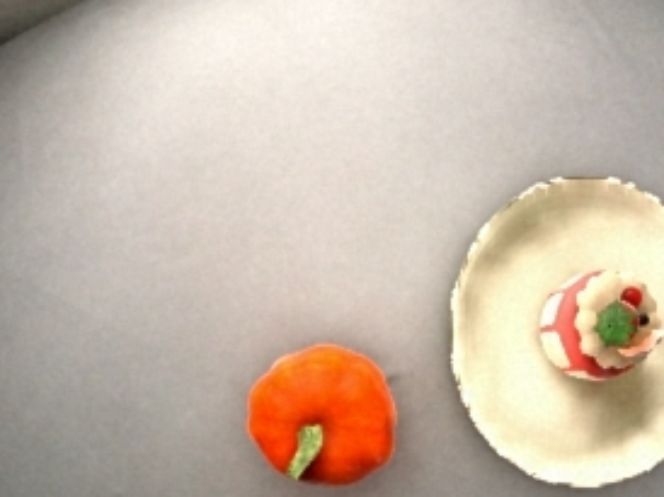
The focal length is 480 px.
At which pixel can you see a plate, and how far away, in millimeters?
[498,272], 286 millimeters

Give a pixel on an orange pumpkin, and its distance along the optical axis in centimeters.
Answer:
[318, 430], 21.9 centimeters

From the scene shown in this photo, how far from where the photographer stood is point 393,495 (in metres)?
0.262

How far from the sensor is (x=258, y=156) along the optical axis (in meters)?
0.324

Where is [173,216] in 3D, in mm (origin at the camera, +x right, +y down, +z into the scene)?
(-110, -20, 318)

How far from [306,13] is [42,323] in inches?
12.56

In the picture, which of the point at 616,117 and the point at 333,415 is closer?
the point at 333,415

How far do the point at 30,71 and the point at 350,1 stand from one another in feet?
1.008

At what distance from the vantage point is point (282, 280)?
0.988 ft

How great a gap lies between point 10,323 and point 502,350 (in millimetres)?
352

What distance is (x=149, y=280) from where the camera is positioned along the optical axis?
1.009ft

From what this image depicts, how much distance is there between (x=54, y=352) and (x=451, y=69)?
1.186ft

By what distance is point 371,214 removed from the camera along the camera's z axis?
0.308 m

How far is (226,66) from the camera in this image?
0.346 m

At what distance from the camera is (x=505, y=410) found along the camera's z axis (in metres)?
0.264

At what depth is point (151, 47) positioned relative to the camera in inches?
14.12

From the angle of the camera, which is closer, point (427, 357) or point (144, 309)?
point (427, 357)

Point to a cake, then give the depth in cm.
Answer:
(587,343), 22.6 cm

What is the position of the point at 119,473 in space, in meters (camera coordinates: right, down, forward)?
(-0.143, 0.154, 0.275)
